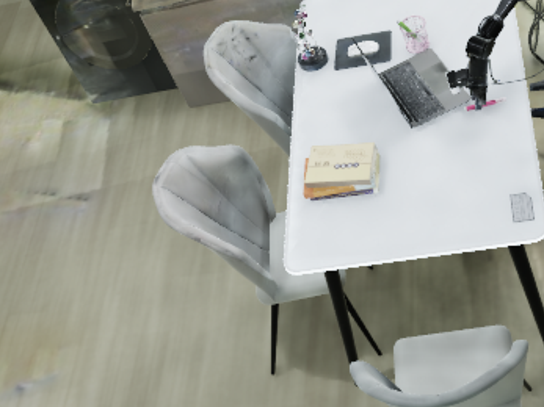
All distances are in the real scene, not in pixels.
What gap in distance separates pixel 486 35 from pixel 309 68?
733 mm

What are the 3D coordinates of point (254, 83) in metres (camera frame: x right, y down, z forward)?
(-0.061, -0.429, 3.393)

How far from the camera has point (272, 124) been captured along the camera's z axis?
320.0 cm

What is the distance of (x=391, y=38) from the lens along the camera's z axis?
3.230 m

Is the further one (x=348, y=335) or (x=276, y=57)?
(x=276, y=57)

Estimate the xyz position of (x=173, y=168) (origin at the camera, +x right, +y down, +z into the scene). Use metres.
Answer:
(-0.309, -0.110, 2.980)

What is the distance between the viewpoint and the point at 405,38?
122.84 inches

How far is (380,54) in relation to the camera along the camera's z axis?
319.8 cm

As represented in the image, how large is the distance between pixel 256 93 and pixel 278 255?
61.2cm

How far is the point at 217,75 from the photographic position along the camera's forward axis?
3197 mm

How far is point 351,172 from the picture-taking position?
2825mm

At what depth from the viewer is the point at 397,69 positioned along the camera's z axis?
3.115 meters

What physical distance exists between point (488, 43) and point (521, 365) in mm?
929

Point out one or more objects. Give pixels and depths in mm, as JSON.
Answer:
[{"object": "open grey laptop", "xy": [427, 102], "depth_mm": 2980}, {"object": "thick yellow book", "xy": [353, 166], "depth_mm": 2837}, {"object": "pink pen holder", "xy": [409, 46], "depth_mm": 3134}, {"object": "chair", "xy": [478, 359], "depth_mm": 2695}]

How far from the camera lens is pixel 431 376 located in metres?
2.708

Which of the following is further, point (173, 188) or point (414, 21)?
point (414, 21)

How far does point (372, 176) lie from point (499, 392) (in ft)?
2.532

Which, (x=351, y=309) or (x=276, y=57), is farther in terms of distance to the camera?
(x=276, y=57)
